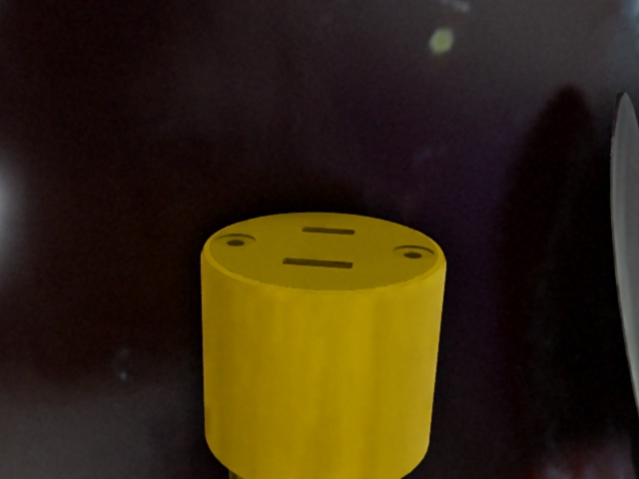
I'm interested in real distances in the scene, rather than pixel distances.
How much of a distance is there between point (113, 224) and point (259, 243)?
0.077ft

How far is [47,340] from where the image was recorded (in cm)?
11.3

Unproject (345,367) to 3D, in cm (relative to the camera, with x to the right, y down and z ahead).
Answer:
(0.3, 1.5, 9.1)

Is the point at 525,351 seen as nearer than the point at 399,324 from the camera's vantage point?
No

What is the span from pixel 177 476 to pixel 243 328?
0.151ft

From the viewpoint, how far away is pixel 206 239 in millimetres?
115

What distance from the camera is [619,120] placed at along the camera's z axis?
11.8cm

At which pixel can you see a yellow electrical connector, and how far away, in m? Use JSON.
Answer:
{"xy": [335, 403], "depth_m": 0.092}

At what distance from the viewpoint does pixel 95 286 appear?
11.3cm

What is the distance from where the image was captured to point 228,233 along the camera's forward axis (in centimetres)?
10.6

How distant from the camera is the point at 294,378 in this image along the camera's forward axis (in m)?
0.09

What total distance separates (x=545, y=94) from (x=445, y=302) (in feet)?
0.12

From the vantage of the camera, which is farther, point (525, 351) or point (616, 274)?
point (525, 351)

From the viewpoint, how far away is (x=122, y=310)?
4.53 inches

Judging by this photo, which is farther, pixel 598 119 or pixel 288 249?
pixel 598 119

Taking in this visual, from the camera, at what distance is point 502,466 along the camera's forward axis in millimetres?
143

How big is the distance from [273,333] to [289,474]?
1.9 centimetres

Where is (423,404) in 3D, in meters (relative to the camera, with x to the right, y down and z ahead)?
(0.013, 0.021, 0.100)
